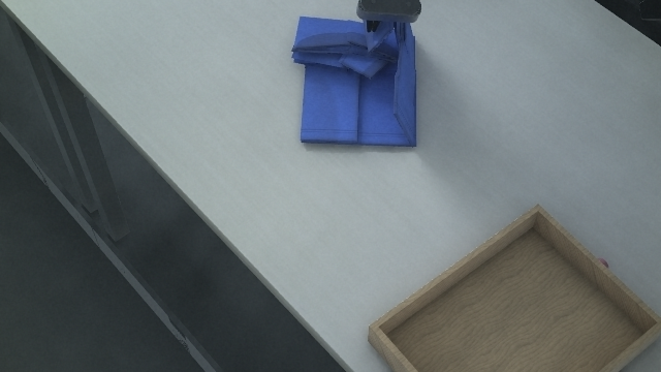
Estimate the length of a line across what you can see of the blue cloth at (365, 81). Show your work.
Physical size ≈ 16.0 cm
Edges: (304, 79), (416, 84)
Size in pixels = sqrt((416 - 304)^2 + (84 - 79)^2) = 112 px
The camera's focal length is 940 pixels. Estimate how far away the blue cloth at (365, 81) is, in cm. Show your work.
Distance from the camera = focal length * physical size / size in pixels = 940 * 16.0 / 112 = 134.3 cm
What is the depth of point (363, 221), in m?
1.232
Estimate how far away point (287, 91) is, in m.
1.356
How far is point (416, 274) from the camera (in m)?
1.188
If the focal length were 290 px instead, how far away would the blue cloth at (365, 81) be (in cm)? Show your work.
Distance from the camera = focal length * physical size / size in pixels = 290 * 16.0 / 112 = 41.4 cm
